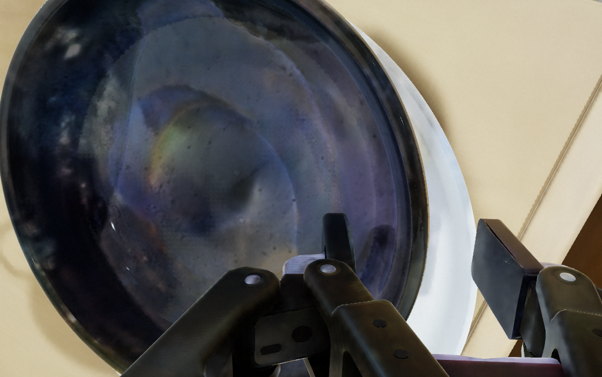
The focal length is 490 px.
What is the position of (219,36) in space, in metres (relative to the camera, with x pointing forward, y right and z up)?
(0.212, -0.035, 0.065)

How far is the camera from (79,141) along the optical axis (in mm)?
242

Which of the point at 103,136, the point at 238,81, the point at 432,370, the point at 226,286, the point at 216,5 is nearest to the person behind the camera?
the point at 432,370

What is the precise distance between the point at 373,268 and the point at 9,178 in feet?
0.545

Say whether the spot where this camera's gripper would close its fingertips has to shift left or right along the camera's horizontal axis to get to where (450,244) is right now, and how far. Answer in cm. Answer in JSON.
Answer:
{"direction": "right", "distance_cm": 2.9}

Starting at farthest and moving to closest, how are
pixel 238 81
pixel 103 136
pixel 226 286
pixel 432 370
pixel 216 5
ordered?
1. pixel 103 136
2. pixel 238 81
3. pixel 216 5
4. pixel 226 286
5. pixel 432 370

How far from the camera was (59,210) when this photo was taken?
242mm

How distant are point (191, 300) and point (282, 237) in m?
0.061

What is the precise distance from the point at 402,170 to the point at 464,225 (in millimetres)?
62

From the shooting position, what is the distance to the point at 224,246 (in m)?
0.254

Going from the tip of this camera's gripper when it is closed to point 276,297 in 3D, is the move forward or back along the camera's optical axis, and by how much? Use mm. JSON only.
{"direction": "back", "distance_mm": 55}

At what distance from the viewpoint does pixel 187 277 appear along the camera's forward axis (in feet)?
0.848

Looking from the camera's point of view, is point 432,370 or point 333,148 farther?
point 333,148

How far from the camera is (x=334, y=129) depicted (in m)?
0.207

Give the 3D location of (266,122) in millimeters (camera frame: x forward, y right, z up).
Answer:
(228, -16, 31)

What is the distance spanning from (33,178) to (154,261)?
0.071 metres

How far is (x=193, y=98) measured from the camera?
23.3cm

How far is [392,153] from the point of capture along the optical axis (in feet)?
0.530

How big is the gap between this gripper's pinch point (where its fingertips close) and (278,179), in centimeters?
8.5

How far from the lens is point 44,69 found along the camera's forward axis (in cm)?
20.7

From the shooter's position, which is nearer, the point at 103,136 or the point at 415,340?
the point at 415,340

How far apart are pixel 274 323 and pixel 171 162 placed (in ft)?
0.511

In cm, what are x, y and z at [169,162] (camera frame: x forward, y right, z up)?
(25.1, -6.7, 1.3)

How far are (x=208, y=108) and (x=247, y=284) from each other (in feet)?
0.460

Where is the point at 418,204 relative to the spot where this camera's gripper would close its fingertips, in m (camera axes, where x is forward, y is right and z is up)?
(-0.015, 0.000, 0.012)

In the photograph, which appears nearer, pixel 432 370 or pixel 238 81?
pixel 432 370

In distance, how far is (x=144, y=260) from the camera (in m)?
0.261
